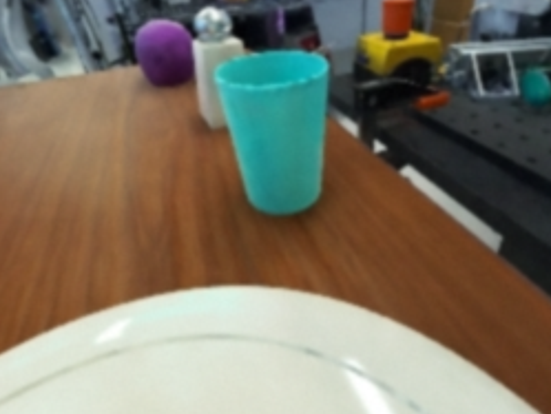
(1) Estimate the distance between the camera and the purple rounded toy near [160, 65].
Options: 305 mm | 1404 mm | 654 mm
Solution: 305 mm
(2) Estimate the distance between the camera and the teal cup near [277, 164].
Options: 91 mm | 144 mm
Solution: 144 mm
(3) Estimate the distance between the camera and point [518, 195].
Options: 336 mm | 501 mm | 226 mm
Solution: 226 mm
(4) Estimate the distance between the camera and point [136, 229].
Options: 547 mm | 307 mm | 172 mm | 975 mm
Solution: 172 mm
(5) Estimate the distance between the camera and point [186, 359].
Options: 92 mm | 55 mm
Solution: 55 mm
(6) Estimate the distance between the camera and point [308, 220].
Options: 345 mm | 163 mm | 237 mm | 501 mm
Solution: 163 mm
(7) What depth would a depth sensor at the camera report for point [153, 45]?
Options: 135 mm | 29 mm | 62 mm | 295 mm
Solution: 295 mm
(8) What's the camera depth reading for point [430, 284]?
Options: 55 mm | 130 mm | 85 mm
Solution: 130 mm
